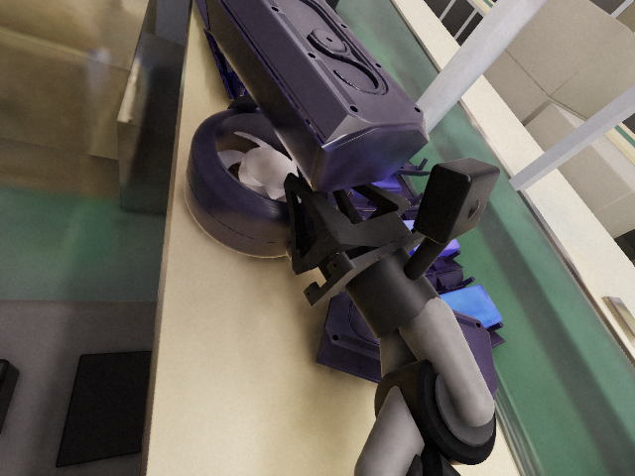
Seen from the camera, the loose rectangular block at (x=620, y=311) lies further off than the dark elongated casing at (x=317, y=37) by about 409mm.
The depth of pixel (x=363, y=415) is 284mm.
Judging by eye, pixel (x=62, y=260) is 913mm from the camera.
As for pixel (x=563, y=196) and pixel (x=248, y=322), the farther away is pixel (x=563, y=196).
In camera coordinates, pixel (x=496, y=13) has a depth of 412mm.
The estimated depth of pixel (x=416, y=264) from the camera is 205mm.
